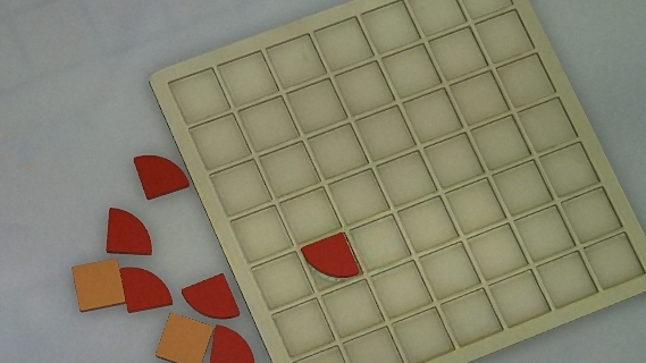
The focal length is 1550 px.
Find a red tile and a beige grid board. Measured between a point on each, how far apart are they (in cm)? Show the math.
Red tile: at (164, 176), depth ≈ 84.6 cm
Beige grid board: at (380, 85), depth ≈ 86.8 cm
Gap across the image ≈ 13.0 cm
Depth gap = 86.8 - 84.6 = 2.2 cm
Straight-line distance = √(gap across the image² + depth gap²) = √(13.0² + 2.2²) = 13.2 cm
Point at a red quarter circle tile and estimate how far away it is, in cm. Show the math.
Pixel: (335, 252)
Edges: (321, 239), (337, 277)
Span in the image = √((337 - 321)² + (277 - 239)²) = 41 px
True span ≈ 2.2 cm
Distance = focal length × true span / span in the image = 1550 × 2.2 / 41 = 83.2 cm
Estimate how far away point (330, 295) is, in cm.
83.6
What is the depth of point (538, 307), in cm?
84.0
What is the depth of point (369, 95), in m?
0.87
